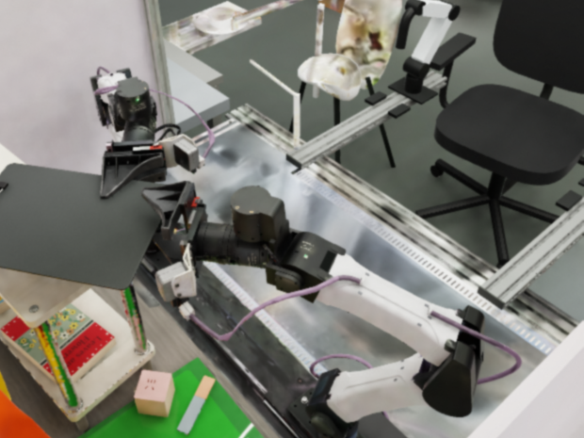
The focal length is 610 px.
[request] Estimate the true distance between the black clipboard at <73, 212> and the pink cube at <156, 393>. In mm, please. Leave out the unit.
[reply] 402
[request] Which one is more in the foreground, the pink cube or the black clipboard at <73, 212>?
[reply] black clipboard
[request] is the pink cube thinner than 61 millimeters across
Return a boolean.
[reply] false
